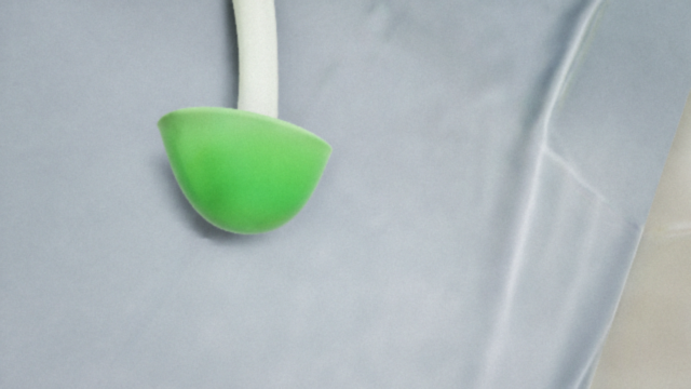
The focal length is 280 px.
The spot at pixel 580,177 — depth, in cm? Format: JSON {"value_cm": 22.9}
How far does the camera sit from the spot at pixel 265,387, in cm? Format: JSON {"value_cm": 15.6}
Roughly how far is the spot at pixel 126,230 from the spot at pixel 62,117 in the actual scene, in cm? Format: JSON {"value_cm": 6.4}
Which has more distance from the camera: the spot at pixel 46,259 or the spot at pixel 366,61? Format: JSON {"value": "spot at pixel 366,61"}
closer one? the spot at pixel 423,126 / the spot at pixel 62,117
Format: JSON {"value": "spot at pixel 62,117"}
